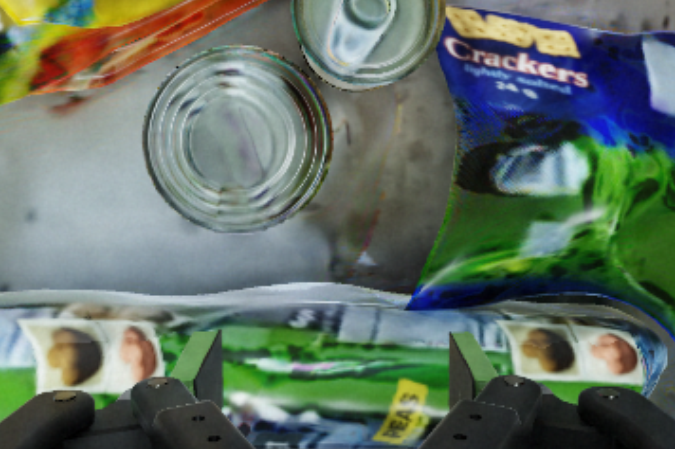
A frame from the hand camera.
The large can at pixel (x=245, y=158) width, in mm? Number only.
73
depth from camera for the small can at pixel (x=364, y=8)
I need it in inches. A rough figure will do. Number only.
10
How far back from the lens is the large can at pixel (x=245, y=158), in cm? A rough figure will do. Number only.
27
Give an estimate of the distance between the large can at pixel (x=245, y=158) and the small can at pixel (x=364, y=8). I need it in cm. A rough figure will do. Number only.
7
